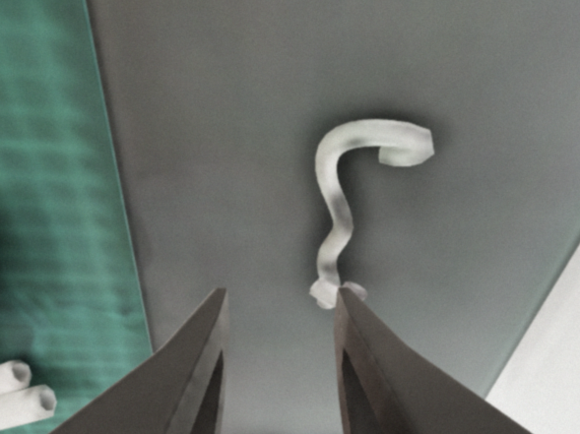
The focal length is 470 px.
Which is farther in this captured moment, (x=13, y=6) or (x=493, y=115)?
(x=493, y=115)

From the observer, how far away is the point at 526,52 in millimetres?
114

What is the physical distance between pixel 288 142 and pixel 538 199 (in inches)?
3.15

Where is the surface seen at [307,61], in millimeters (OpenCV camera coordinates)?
(4, -38, 114)

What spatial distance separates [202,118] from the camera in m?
0.122

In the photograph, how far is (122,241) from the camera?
14.5 cm

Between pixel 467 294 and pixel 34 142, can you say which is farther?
pixel 467 294

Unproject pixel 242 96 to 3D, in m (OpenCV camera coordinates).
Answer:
(-0.012, -0.031, 0.119)

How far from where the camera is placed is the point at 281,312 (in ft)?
0.566

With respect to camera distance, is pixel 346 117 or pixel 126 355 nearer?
pixel 346 117

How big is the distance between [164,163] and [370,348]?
8.0 cm

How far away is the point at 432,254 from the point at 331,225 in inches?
1.48

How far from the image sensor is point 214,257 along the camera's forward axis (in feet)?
0.505

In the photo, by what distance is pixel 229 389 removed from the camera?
20.4 cm

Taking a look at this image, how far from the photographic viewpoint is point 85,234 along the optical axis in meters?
0.143

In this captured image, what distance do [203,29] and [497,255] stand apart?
0.386ft

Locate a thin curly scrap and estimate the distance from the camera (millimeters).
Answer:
[399, 148], 120 millimeters

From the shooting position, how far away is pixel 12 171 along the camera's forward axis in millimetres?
128
